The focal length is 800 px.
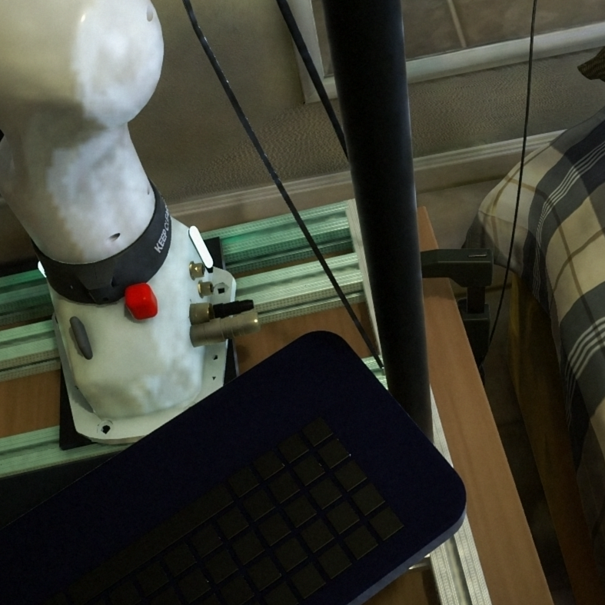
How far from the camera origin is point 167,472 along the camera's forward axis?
52.5 centimetres

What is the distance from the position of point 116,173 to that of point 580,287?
1.853ft

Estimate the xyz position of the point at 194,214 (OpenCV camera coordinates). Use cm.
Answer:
(-24.3, -20.0, 182.8)

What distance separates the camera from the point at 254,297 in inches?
31.88

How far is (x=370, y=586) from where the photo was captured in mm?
465

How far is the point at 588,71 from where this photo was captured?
48.07 inches

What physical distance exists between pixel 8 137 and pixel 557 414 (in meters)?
0.868

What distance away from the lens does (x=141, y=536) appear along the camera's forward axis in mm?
503

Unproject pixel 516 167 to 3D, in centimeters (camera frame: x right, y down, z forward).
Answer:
(33.2, -20.9, 123.5)

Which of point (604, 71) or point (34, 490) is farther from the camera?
point (604, 71)

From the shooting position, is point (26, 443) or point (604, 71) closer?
point (26, 443)

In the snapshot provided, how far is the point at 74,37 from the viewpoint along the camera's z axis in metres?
0.471

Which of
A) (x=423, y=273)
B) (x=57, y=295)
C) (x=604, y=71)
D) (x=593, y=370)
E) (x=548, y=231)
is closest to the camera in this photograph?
(x=57, y=295)

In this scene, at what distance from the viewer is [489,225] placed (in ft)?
4.134

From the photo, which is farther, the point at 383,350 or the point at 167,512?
the point at 383,350

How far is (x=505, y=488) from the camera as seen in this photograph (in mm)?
697

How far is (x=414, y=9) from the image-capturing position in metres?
1.635

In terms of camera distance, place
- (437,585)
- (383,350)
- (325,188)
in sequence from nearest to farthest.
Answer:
(383,350)
(437,585)
(325,188)

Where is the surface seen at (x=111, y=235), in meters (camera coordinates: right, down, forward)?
(-0.157, -0.055, 0.667)

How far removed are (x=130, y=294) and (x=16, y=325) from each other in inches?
10.82

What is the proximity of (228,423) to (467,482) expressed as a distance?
27.0 centimetres

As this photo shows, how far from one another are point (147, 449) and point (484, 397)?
1.136 ft

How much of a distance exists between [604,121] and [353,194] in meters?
0.791
